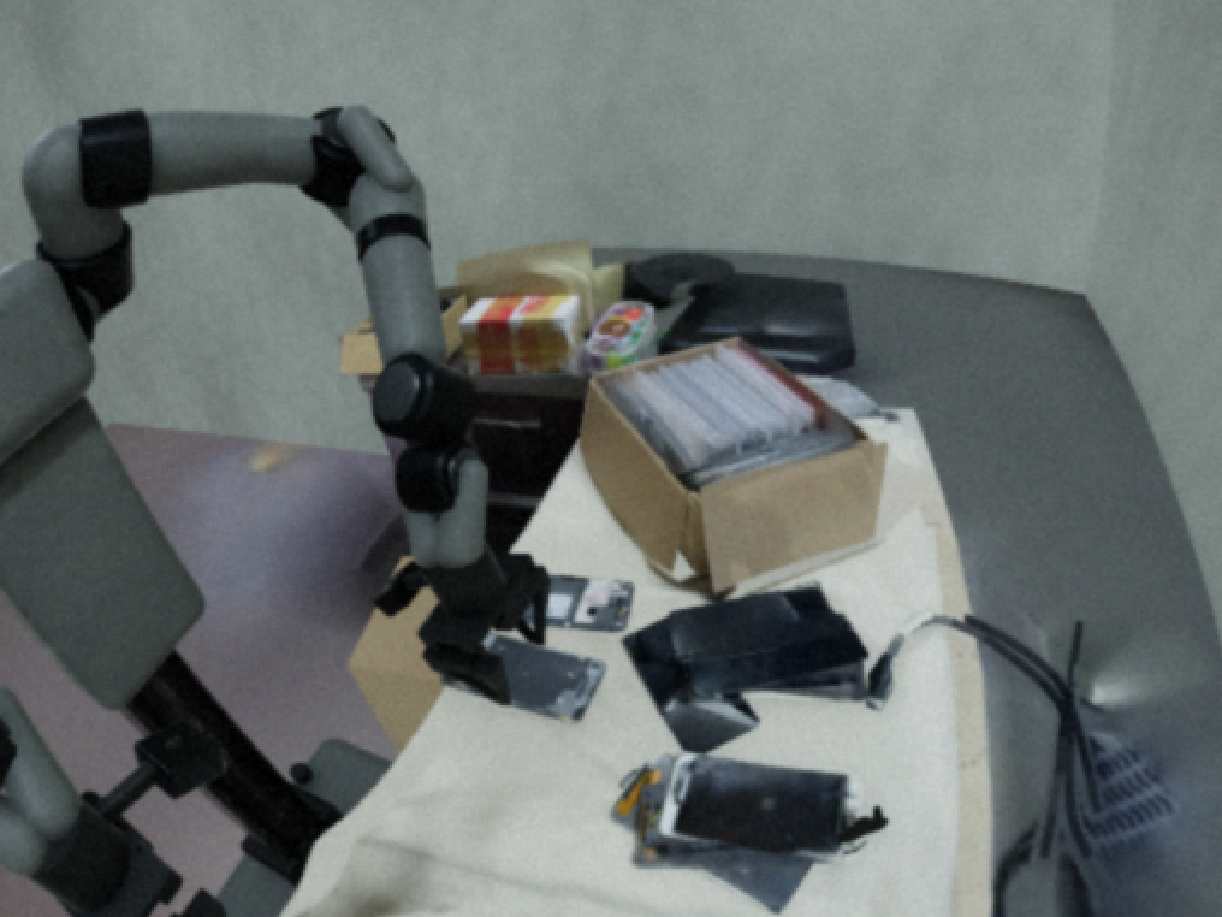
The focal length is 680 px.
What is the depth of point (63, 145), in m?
0.362
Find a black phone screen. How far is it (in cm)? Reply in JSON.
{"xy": [835, 829], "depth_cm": 46.1}
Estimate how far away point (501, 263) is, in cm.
127.2
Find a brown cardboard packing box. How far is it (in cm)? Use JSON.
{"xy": [807, 501], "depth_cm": 66.3}
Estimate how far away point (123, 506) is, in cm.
53.6
